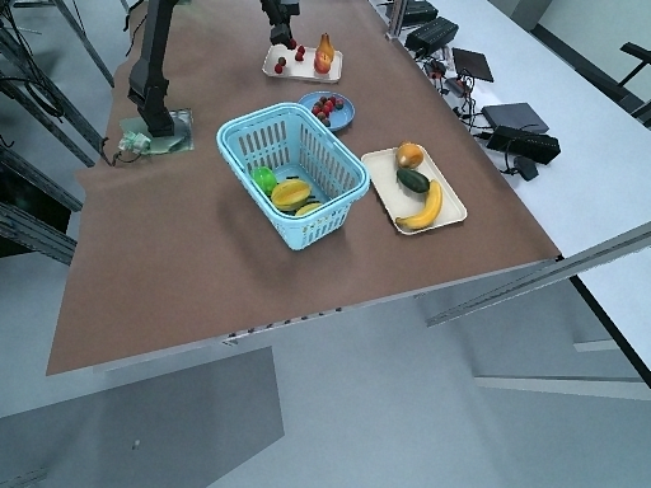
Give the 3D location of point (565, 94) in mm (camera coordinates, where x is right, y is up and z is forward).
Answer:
(1013, 631, 1033)

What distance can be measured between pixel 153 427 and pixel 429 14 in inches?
90.30

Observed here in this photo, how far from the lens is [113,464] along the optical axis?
3.133ft

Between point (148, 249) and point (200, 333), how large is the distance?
0.253m

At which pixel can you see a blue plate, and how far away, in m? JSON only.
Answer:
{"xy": [342, 115], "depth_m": 0.868}

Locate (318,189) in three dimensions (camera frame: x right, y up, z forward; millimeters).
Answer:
(-20, 155, 701)

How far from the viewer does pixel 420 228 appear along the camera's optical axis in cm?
66.6

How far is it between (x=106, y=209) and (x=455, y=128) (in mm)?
1109

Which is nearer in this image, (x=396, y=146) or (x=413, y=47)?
(x=396, y=146)

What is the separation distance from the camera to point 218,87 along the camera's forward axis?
2.970 ft

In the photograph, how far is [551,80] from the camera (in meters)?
1.079

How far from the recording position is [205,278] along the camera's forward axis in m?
0.567

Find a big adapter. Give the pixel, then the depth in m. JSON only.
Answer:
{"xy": [542, 151], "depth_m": 0.787}

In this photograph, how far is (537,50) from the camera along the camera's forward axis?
1.206 meters

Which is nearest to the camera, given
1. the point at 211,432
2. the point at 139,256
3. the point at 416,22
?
the point at 139,256

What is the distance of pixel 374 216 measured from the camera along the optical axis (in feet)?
2.230

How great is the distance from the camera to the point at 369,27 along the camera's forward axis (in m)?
1.207

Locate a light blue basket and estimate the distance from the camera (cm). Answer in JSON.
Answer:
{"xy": [257, 121], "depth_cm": 57.7}

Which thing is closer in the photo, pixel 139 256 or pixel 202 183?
pixel 139 256

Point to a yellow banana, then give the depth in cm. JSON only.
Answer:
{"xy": [435, 188], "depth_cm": 68.2}

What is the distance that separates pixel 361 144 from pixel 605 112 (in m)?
1.051
